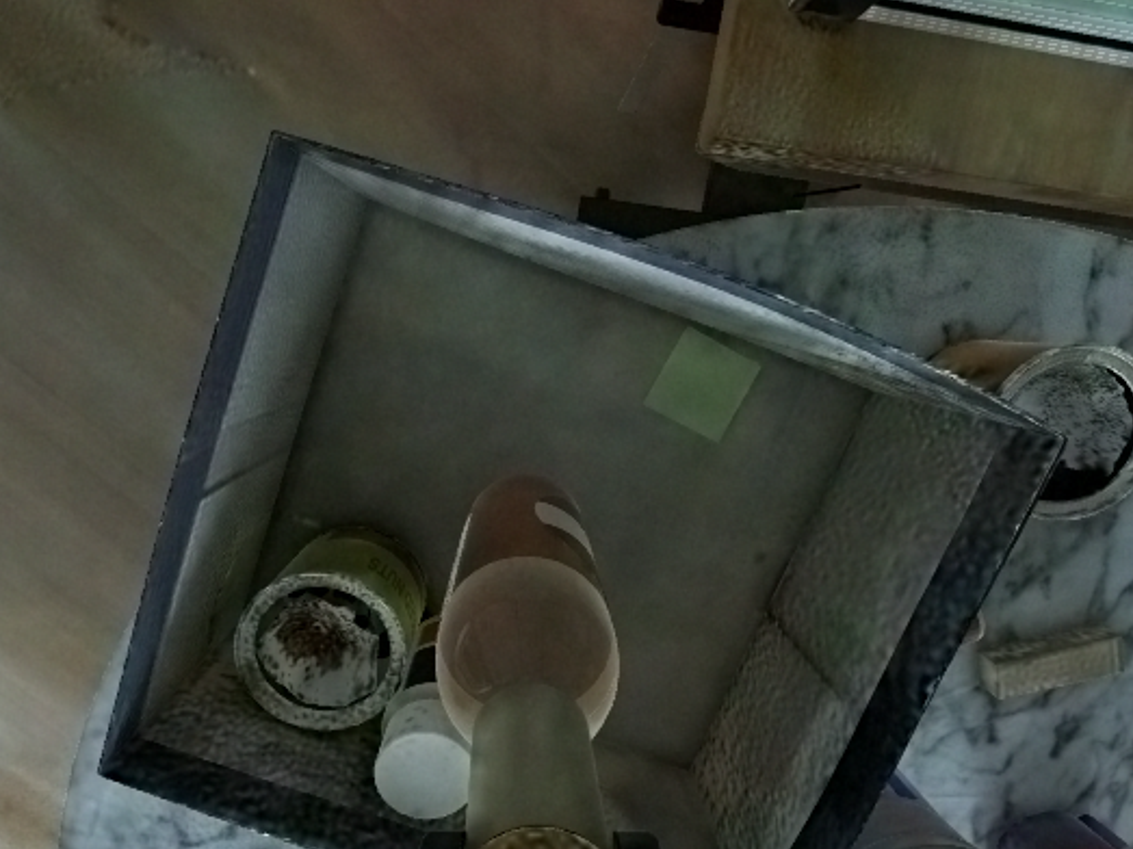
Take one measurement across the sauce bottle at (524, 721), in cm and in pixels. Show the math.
True size ~ 3.6 cm
Edges: (453, 725), (606, 717)
Apparent size = sqrt((606 - 453)**2 + (725 - 717)**2) = 153 px
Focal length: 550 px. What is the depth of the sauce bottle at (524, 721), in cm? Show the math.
Depth = focal length * true size / apparent size = 550 * 3.6 / 153 = 12.9 cm
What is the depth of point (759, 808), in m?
0.289
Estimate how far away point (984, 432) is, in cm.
23.9
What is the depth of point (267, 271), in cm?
21.5
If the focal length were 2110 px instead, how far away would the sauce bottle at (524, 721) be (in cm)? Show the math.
Depth = focal length * true size / apparent size = 2110 * 3.6 / 153 = 49.6 cm
